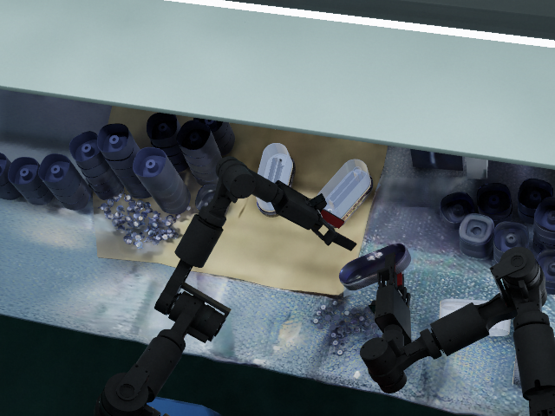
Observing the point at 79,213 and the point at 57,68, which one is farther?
the point at 79,213

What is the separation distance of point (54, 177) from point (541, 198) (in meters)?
1.23

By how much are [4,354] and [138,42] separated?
4.985 ft

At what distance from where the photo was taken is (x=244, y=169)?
7.481 feet

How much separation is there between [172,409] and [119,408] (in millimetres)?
920

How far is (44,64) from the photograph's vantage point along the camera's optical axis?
248.7 cm

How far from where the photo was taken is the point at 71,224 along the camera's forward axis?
2875mm

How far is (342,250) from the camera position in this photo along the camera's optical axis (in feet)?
8.83

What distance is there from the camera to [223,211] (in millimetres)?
2326

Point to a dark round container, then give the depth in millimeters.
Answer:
(108,142), 2683 millimeters

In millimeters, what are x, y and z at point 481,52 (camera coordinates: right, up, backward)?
(434, 330, -2289)

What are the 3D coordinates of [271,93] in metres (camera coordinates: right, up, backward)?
(-0.012, 0.250, -2.342)

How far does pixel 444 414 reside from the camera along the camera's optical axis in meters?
3.22

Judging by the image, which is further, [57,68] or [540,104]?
[57,68]

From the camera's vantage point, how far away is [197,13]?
8.100ft

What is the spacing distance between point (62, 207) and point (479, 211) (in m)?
1.10

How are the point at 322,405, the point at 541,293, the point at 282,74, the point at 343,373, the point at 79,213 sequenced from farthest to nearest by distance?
1. the point at 322,405
2. the point at 79,213
3. the point at 343,373
4. the point at 282,74
5. the point at 541,293

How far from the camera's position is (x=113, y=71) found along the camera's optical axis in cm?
244.3
